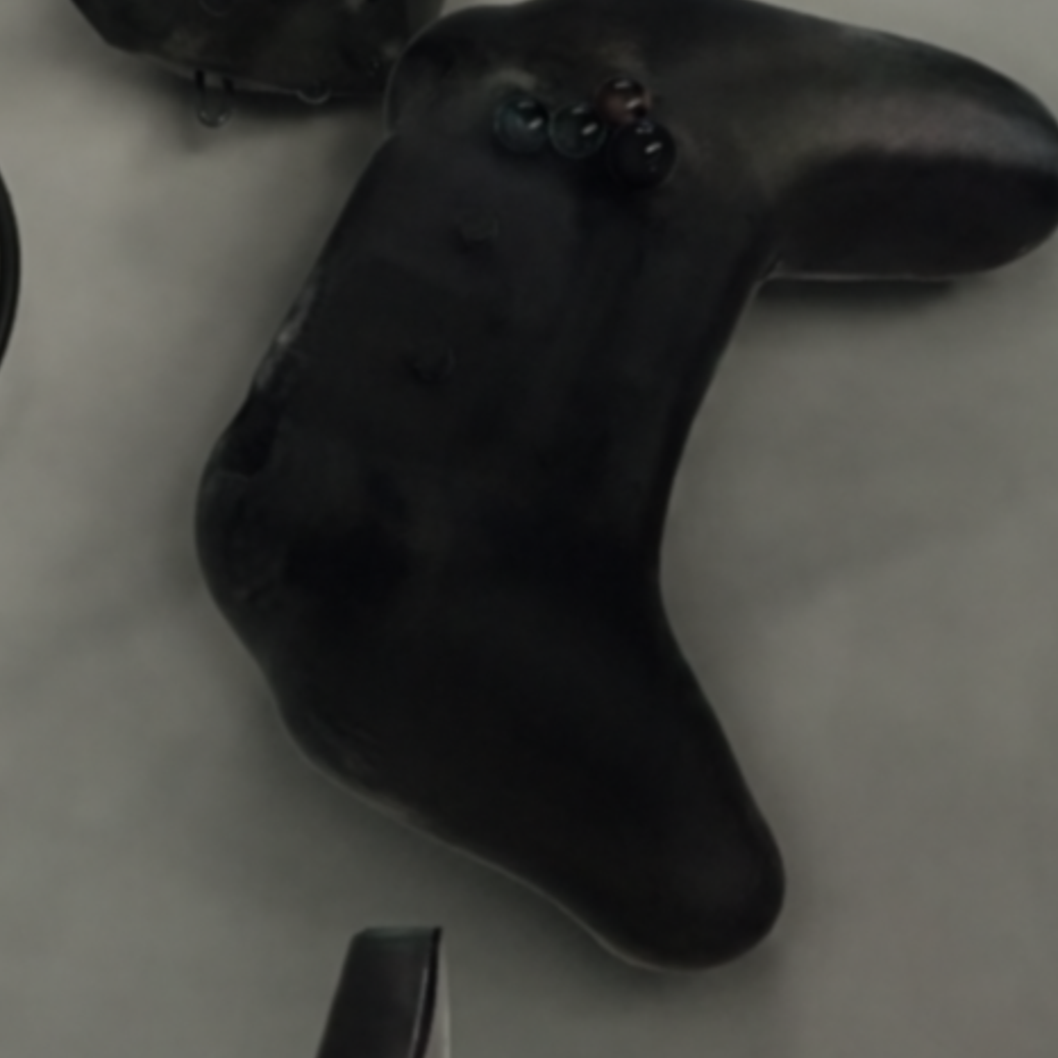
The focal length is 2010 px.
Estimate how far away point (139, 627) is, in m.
0.336
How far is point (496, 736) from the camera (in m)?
0.278
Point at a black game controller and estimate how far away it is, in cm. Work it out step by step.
Position in the image: (600, 241)
Edges: (431, 837), (774, 4)
Size in pixels = sqrt((774 - 431)^2 + (837 - 4)^2) = 901 px
Actual size: about 14.1 cm
Depth = focal length * actual size / size in pixels = 2010 * 14.1 / 901 = 31.5 cm
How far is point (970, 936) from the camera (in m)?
0.310
